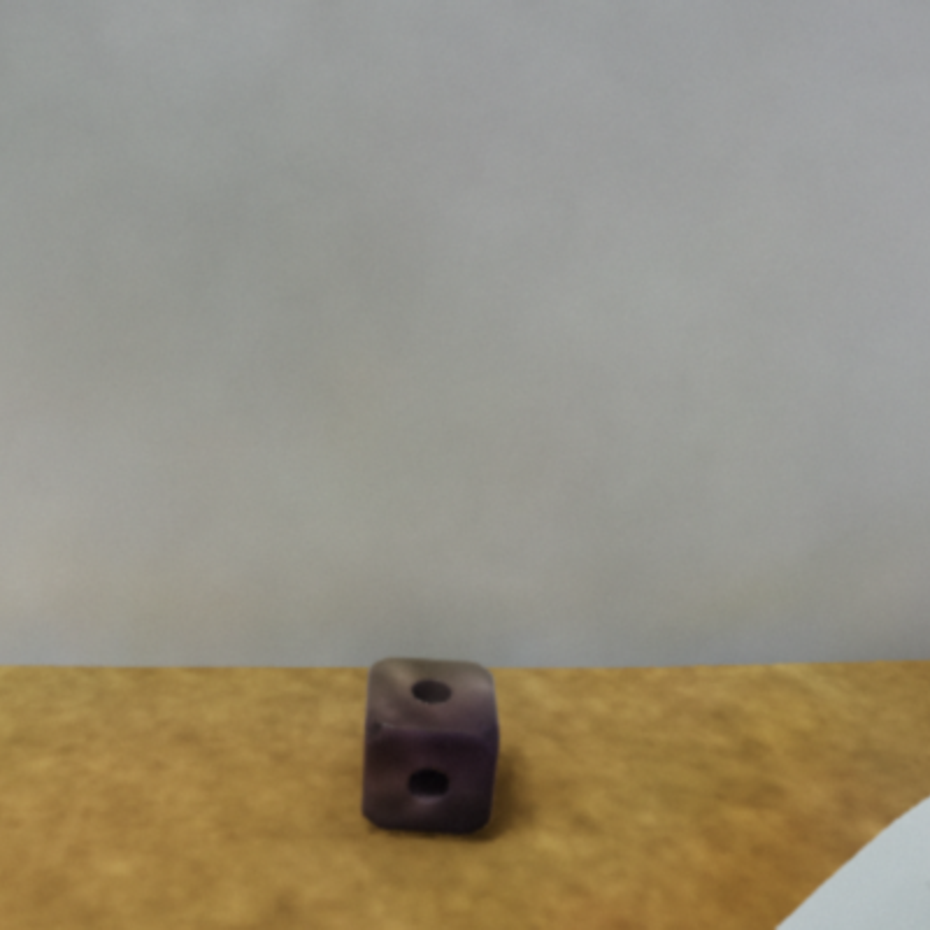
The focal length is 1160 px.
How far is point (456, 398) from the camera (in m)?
0.34
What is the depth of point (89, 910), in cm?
29.0
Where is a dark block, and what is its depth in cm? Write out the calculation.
Pixel: (415, 719)
Opposite edges: (426, 831), (436, 658)
Apparent size = √((436 − 426)² + (831 − 658)²) = 173 px
Physical size ≈ 4.7 cm
Depth = focal length × physical size ÷ apparent size = 1160 × 4.7 ÷ 173 = 31.5 cm
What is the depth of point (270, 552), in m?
0.37
